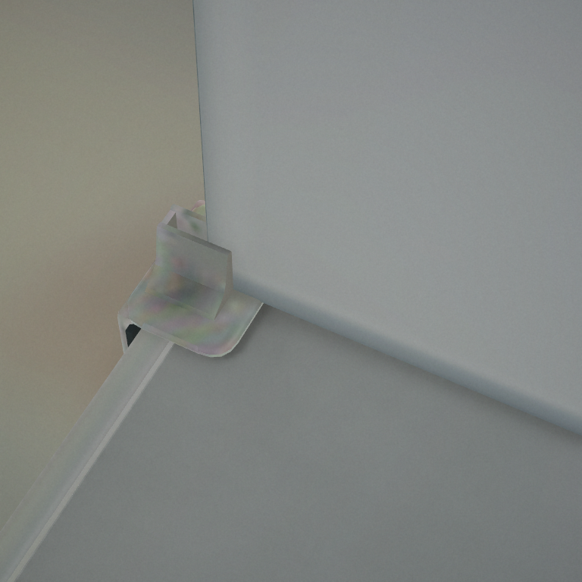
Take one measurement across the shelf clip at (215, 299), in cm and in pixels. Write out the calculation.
Physical span ≈ 3.8 cm
Edges: (147, 269), (253, 317)
Span in the image = √((253 − 147)² + (317 − 269)²) = 116 px
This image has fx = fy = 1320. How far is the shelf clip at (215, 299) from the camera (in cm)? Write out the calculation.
Distance from the camera = focal length × physical span ÷ span in the image = 1320 × 3.8 ÷ 116 = 43.2 cm
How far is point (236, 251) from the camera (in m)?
0.394
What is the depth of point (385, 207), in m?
0.346
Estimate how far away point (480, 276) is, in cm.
34.9
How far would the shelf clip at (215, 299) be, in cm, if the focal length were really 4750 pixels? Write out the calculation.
Distance from the camera = focal length × physical span ÷ span in the image = 4750 × 3.8 ÷ 116 = 155.6 cm
